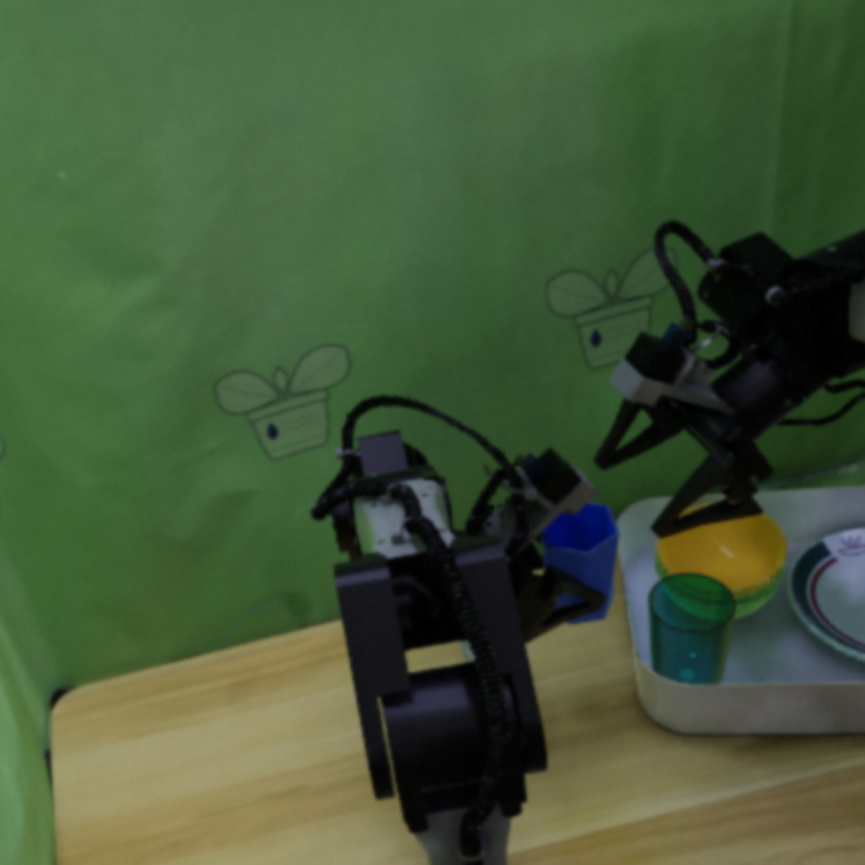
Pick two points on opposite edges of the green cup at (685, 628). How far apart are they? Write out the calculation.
True size ≈ 6.8 cm
Edge pixels: (650, 628), (730, 628)
Size in the image = 730 - 650 = 80 px
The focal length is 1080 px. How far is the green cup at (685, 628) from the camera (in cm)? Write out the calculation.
Depth = focal length * true size / size in the image = 1080 * 6.8 / 80 = 91.8 cm
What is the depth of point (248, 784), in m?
1.031
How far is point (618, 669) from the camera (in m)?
1.057
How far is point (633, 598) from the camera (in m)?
1.121
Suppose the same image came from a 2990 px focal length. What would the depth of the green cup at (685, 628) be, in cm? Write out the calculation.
Depth = focal length * true size / size in the image = 2990 * 6.8 / 80 = 254.2 cm
